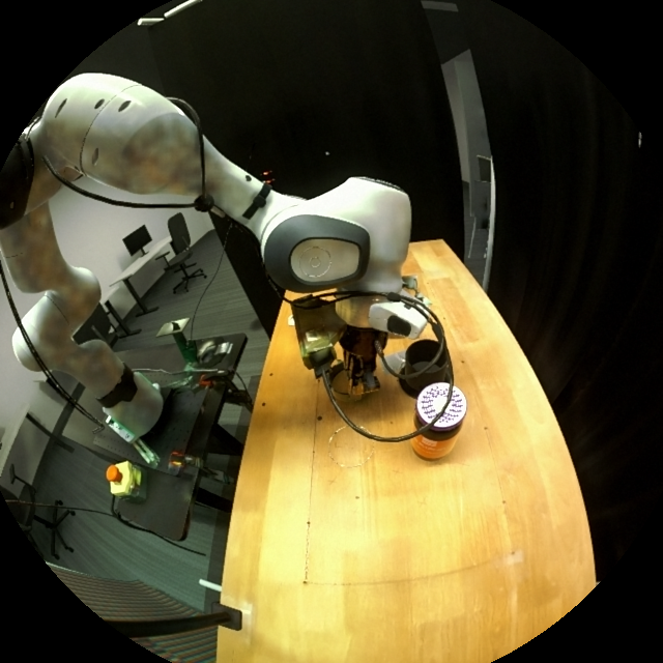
Question: how far between pixel (386, 116) and the stop button at (131, 488)
Answer: I get 126.6cm.

Question: What distance is pixel (547, 509) from the camera at?
Answer: Estimated at 21.6cm.

Question: Camera distance of the stop button at (131, 488)?
Answer: Estimated at 35.5cm.

Question: Along the viewing direction, how far away is pixel (582, 390)?
Answer: About 48.5cm.

Question: Need depth of pixel (440, 287) from the camera.
Answer: Estimated at 66.2cm.

Question: For this image, determine the depth of pixel (231, 141).
Answer: Maybe 66.8cm.

